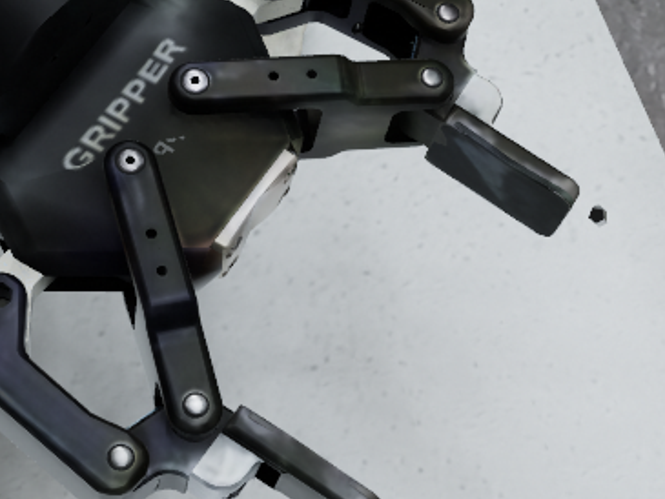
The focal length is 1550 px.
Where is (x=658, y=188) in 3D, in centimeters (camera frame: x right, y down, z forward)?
(10.7, -2.0, 50.6)

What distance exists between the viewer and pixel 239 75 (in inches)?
14.24

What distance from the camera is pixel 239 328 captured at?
0.50 meters

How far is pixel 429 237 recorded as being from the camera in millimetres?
507

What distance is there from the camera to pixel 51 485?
477 mm

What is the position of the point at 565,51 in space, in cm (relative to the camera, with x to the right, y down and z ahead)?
(8.2, -6.9, 54.0)

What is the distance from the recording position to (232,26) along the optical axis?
1.229ft

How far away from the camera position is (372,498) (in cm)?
33.5

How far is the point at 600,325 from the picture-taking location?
483 millimetres

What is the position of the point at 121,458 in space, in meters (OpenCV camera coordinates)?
(-0.044, 0.044, 0.328)

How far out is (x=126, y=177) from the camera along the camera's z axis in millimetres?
348

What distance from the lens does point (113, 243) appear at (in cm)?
34.9
